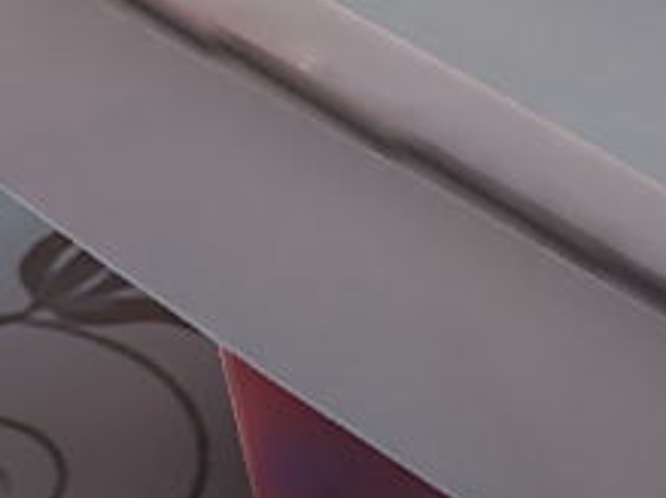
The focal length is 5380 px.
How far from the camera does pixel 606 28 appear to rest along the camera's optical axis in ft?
2.073

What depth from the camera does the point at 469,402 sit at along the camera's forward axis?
1.807ft

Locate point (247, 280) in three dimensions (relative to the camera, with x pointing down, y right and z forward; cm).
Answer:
(0.3, -0.9, 57.4)

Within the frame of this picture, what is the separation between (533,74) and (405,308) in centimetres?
8.0

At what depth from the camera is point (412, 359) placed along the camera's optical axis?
0.556 m

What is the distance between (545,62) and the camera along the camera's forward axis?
627 millimetres

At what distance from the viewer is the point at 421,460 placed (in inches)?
22.21

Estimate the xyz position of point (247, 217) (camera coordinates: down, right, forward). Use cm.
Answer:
(-0.3, -0.9, 56.8)

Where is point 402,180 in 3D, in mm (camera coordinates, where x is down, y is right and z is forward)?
(-7, 7, 540)

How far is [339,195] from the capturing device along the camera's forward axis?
1.807 ft

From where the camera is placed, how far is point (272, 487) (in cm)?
66.6

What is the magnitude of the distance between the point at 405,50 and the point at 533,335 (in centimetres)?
3.2

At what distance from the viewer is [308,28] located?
532 millimetres

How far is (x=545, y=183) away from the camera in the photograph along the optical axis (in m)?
0.508
